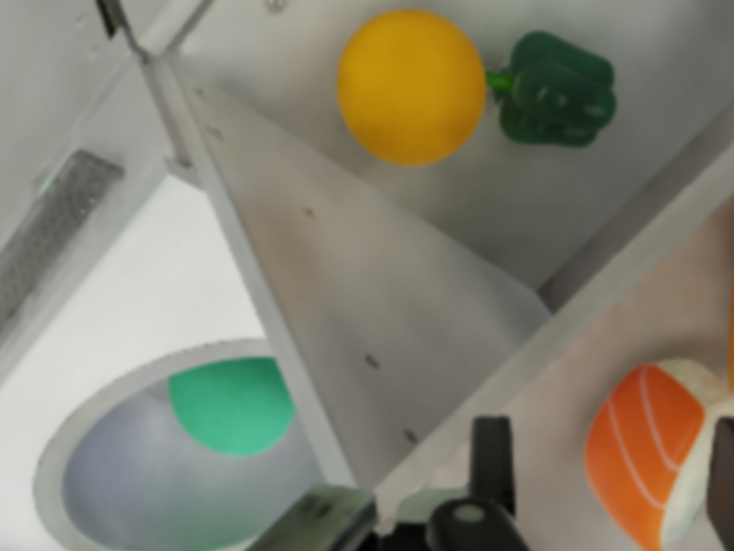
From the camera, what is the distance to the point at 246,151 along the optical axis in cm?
36.1

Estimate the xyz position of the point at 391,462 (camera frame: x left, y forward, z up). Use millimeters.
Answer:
(-7, 240, -53)

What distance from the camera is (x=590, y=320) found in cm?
19.1

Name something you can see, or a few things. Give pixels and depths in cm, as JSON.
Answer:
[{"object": "toy sushi", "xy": [669, 421], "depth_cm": 19.1}, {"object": "yellow ball", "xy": [418, 94], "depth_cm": 36.0}]

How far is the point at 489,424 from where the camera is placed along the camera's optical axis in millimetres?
158

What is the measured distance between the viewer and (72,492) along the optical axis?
42.4cm

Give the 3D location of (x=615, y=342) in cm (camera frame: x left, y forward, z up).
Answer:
(-5.9, 19.8, -1.6)

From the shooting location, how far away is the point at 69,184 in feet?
1.232

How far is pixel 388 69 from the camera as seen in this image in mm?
362

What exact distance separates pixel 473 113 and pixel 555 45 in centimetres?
6.6

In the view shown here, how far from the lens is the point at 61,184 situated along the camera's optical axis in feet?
1.251

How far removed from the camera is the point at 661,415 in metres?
0.193
